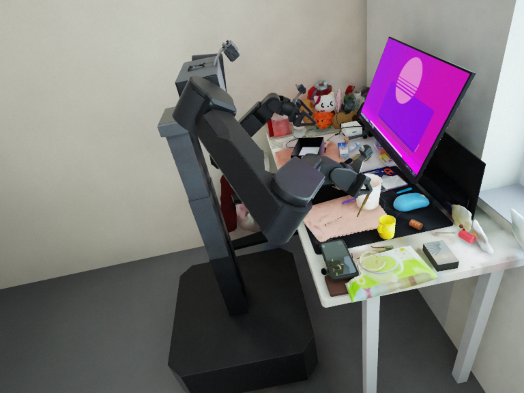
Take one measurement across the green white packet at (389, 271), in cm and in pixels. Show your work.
Physical size ~ 22.4 cm
Opposite edges: (345, 283), (424, 262)
Size in pixels = sqrt((424 - 345)**2 + (283 - 262)**2) = 82 px
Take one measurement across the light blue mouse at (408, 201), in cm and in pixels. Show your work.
Physical size ~ 10.9 cm
Opposite edges: (393, 205), (426, 197)
Size in pixels = sqrt((426 - 393)**2 + (205 - 197)**2) = 34 px
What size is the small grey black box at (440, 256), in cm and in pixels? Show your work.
Physical size ~ 8.8 cm
Opposite edges: (430, 242), (450, 269)
Size in pixels = sqrt((450 - 430)**2 + (269 - 242)**2) = 34 px
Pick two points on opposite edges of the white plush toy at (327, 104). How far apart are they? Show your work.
Physical size ~ 10.7 cm
Opposite edges: (314, 104), (335, 104)
Size in pixels = 335 - 314 = 21 px
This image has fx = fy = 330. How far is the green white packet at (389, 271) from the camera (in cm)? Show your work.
Depth = focal length * physical size / size in pixels = 330 * 22.4 / 82 = 90.1 cm
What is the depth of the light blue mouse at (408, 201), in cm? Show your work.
Depth = focal length * physical size / size in pixels = 330 * 10.9 / 34 = 105.8 cm
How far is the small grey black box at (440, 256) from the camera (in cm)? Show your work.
Depth = focal length * physical size / size in pixels = 330 * 8.8 / 34 = 85.4 cm
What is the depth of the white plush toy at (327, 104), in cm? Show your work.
Depth = focal length * physical size / size in pixels = 330 * 10.7 / 21 = 168.1 cm
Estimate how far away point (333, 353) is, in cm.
149.9
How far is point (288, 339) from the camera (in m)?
1.330
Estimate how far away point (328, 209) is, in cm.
118.4
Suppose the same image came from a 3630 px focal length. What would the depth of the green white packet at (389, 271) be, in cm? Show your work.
Depth = focal length * physical size / size in pixels = 3630 * 22.4 / 82 = 991.6 cm
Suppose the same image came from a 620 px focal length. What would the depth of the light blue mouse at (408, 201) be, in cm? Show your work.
Depth = focal length * physical size / size in pixels = 620 * 10.9 / 34 = 198.8 cm
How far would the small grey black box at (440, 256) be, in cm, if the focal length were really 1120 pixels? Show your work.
Depth = focal length * physical size / size in pixels = 1120 * 8.8 / 34 = 289.9 cm
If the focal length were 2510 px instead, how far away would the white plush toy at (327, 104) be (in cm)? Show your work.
Depth = focal length * physical size / size in pixels = 2510 * 10.7 / 21 = 1278.9 cm
